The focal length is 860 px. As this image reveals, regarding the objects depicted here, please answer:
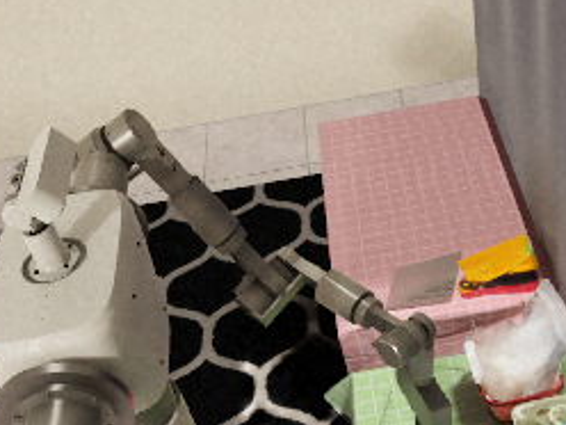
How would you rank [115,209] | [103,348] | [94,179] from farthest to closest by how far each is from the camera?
1. [94,179]
2. [115,209]
3. [103,348]

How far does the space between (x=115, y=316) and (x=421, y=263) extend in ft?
4.215

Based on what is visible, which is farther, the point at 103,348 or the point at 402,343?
the point at 402,343

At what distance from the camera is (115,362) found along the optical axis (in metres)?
1.153

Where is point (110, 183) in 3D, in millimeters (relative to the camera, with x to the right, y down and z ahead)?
(-287, -47, 1476)

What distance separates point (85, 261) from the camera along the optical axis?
121.6 cm

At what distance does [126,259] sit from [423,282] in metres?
1.169

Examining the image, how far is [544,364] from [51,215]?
1.127 metres

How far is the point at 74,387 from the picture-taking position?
3.638ft

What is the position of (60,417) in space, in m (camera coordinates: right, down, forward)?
(-0.274, 0.254, 1.092)

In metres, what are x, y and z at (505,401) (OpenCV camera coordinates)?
(0.469, 0.399, 1.770)

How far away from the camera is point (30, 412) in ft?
3.670

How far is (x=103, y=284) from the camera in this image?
1.172 meters

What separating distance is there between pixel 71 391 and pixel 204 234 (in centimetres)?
56.2

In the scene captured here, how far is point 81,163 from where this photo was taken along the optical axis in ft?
5.047

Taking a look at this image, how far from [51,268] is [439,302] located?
1.199 metres

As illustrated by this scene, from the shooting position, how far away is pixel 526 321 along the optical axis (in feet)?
6.086

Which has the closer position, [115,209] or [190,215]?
[115,209]

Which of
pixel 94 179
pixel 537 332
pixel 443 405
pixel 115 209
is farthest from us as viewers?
pixel 537 332

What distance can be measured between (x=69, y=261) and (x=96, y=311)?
0.395ft

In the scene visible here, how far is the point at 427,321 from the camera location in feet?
5.012

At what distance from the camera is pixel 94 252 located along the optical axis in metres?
1.227
